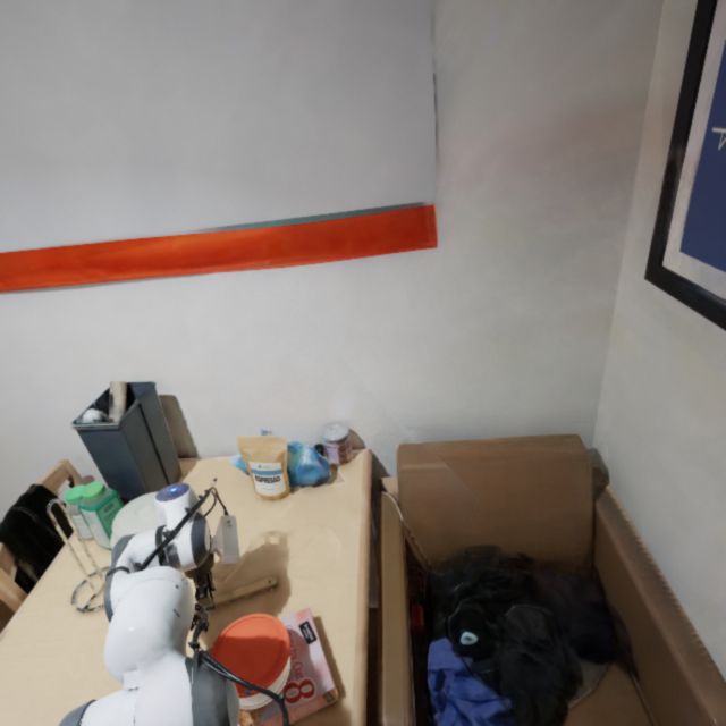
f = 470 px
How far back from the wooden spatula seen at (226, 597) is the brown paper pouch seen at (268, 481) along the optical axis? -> ~0.25 m
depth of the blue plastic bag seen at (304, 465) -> ~1.45 m
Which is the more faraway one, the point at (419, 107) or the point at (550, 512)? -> the point at (550, 512)
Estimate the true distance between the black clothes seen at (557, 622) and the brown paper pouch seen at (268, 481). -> ~0.92 m
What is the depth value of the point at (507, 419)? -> ~1.59 m
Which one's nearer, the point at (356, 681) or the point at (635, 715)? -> the point at (356, 681)
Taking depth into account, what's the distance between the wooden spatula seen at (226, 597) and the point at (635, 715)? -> ~1.05 m
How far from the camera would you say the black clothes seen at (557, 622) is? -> ~1.33 m
